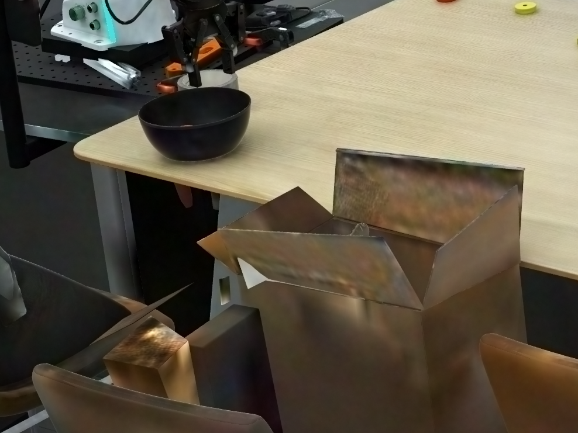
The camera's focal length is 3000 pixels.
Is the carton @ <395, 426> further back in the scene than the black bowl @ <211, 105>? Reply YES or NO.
NO.
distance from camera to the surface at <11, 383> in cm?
440 cm.
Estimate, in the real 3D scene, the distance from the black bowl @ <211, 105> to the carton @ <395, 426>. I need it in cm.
82 cm.
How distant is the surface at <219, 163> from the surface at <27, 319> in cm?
36 cm.
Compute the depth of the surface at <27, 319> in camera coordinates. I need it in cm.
439 cm.
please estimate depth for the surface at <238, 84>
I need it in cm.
465 cm.
